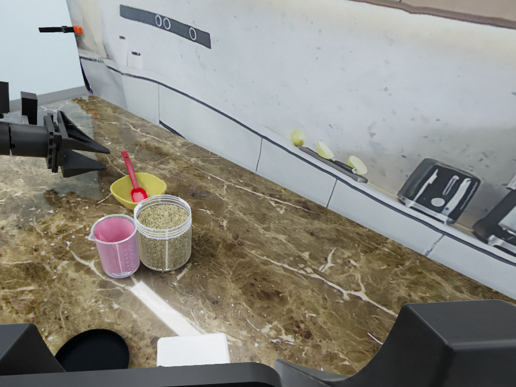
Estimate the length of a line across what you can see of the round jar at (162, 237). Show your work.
Physical span ~ 12.0 cm
Edges: (162, 194), (162, 271)
Apparent span = 271 - 194 = 77 px
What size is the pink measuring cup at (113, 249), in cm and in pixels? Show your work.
Physical span ~ 9.4 cm
Edges: (111, 214), (116, 278)
Apparent span = sqrt((116 - 111)**2 + (278 - 214)**2) = 64 px
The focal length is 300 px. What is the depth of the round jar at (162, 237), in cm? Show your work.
Distance from the camera = focal length * physical span / apparent span = 300 * 12.0 / 77 = 46.8 cm
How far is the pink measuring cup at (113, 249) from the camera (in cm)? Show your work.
Distance from the camera = focal length * physical span / apparent span = 300 * 9.4 / 64 = 44.1 cm
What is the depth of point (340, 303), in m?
0.449
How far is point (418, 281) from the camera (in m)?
0.495
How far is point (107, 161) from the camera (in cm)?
70.0
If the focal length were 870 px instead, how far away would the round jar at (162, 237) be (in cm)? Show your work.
Distance from the camera = focal length * physical span / apparent span = 870 * 12.0 / 77 = 135.6 cm
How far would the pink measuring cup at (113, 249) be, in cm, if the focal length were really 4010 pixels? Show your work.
Distance from the camera = focal length * physical span / apparent span = 4010 * 9.4 / 64 = 589.0 cm
